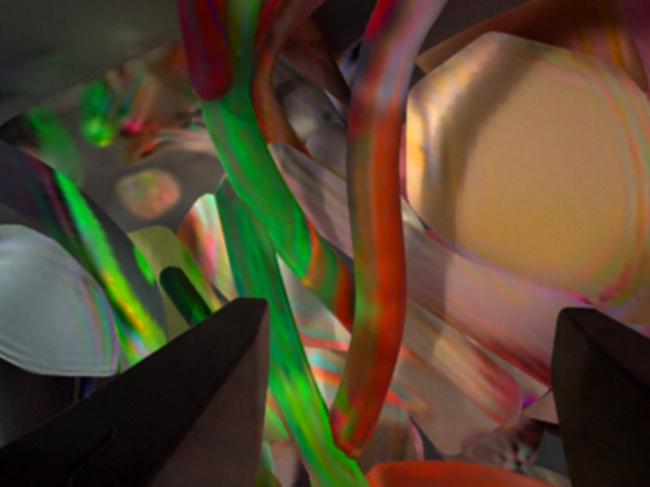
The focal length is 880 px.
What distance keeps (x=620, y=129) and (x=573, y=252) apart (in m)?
0.03

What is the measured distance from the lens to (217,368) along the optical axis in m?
0.08

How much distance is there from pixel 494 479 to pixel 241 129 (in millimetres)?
79

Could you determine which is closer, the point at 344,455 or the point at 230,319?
the point at 230,319

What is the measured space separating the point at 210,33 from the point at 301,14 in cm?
3.7

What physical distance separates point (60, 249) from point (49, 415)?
4.2 cm

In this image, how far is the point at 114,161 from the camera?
8.56 inches

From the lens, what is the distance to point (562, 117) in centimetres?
16.7

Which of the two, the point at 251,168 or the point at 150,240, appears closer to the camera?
the point at 251,168

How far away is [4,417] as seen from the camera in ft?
0.62

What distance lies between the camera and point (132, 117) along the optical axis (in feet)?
0.67

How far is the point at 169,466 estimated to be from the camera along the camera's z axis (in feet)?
0.22

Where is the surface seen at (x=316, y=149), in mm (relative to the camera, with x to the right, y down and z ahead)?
(-2, -20, 184)

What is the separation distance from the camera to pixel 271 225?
15.5cm

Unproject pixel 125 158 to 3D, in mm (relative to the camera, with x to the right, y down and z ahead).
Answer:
(-49, -21, 218)

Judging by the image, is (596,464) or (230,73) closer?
(596,464)

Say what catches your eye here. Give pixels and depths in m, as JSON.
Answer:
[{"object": "peach shell", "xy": [517, 114], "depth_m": 0.169}, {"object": "long curved tube", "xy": [394, 31], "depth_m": 0.127}, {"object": "curved multicolored band", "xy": [126, 279], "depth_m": 0.157}]

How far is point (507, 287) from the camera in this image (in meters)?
0.16
